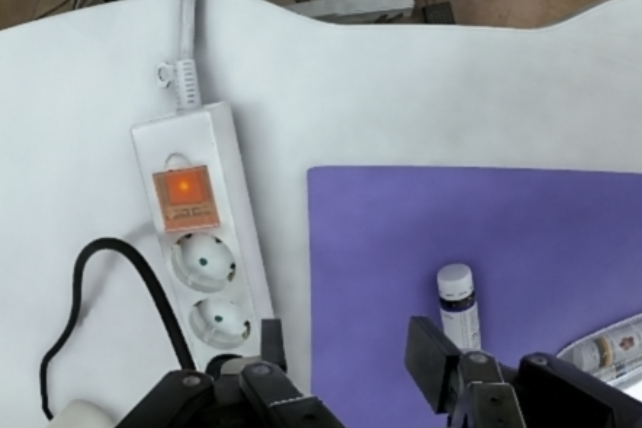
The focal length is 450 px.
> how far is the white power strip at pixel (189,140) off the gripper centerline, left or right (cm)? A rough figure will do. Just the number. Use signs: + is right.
-7
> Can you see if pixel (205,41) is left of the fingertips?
Yes.
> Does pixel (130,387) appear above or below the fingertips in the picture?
Below.
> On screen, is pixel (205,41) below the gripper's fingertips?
No.
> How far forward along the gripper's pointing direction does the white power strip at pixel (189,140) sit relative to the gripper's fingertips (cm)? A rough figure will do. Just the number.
8
